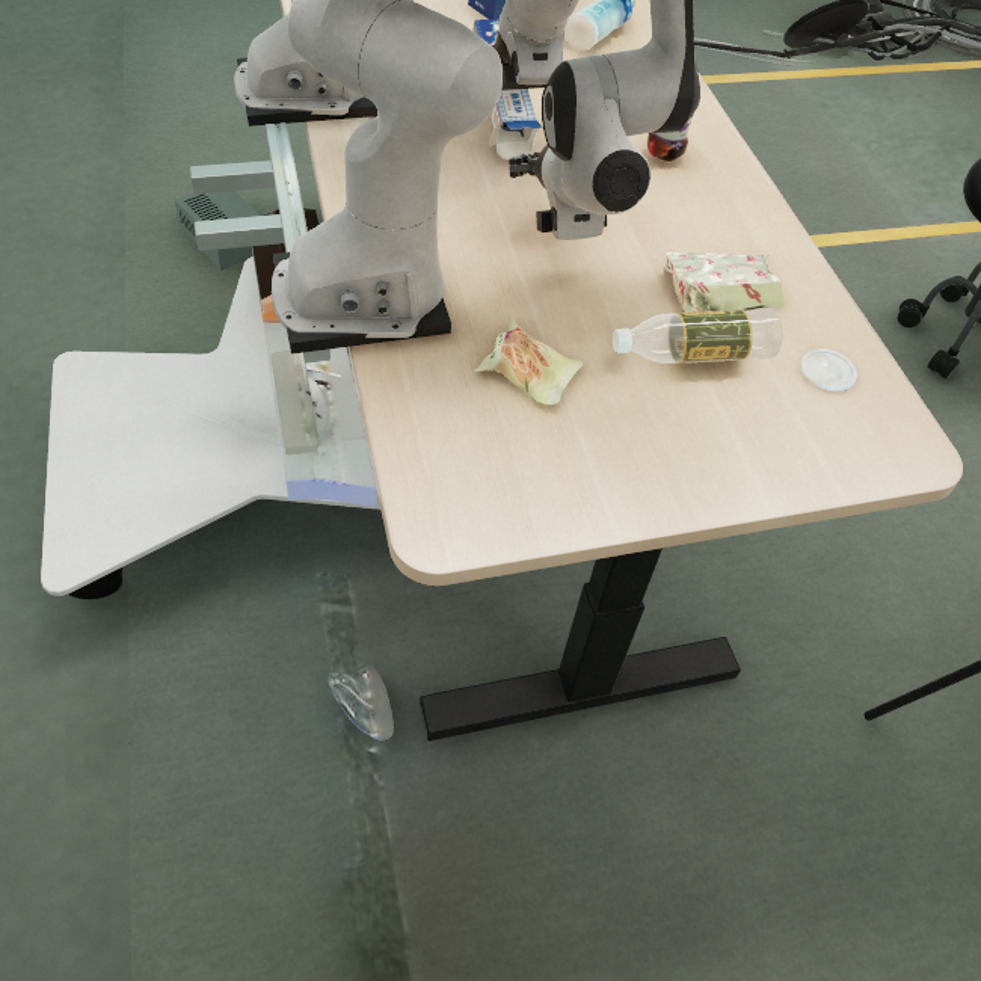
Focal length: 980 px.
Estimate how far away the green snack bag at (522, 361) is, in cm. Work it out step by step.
True size ≈ 10.4 cm
Endpoints: (495, 345), (564, 388)
Size in the image = √((564 - 495)² + (388 - 345)²) = 81 px
Depth = focal length · true size / size in the image = 980 · 10.4 / 81 = 125.8 cm
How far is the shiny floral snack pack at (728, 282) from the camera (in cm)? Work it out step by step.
True size ≈ 14.3 cm
Endpoints: (673, 282), (780, 282)
Size in the image = 780 - 673 = 107 px
Depth = focal length · true size / size in the image = 980 · 14.3 / 107 = 131.0 cm
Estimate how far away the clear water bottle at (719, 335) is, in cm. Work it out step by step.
True size ≈ 18.9 cm
Endpoints: (632, 340), (782, 332)
Size in the image = √((782 - 632)² + (340 - 332)²) = 150 px
Depth = focal length · true size / size in the image = 980 · 18.9 / 150 = 123.5 cm
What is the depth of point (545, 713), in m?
1.648
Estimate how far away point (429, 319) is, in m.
1.246
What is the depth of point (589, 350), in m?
1.259
